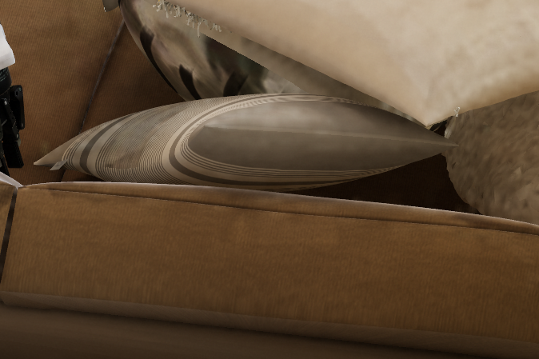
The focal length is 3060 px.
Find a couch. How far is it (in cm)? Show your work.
Position in the image: (215, 261)
Opposite edges: (268, 331), (283, 192)
Span in the image = √((283 - 268)² + (331 - 192)²) = 140 px
Physical span ≈ 16.6 cm
Depth = focal length · physical span / span in the image = 3060 · 16.6 / 140 = 362.8 cm
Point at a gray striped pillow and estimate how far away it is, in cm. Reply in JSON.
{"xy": [203, 135], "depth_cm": 359.5}
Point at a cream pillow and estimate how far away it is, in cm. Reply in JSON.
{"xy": [358, 9], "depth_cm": 368.9}
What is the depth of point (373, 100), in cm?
395.3
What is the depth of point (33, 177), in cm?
419.5
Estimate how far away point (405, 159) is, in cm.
368.9
